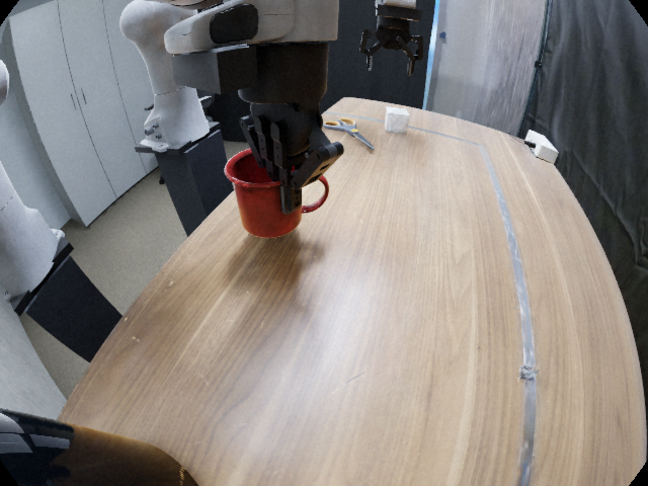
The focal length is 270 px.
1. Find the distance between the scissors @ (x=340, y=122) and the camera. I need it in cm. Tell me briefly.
The scissors @ (x=340, y=122) sits about 64.1 cm away.
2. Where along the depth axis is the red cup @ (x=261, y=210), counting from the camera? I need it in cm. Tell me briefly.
The depth is 28.0 cm.
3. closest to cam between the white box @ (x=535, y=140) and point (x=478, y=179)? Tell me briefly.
I'd say point (x=478, y=179).
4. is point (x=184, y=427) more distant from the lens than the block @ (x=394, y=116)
no
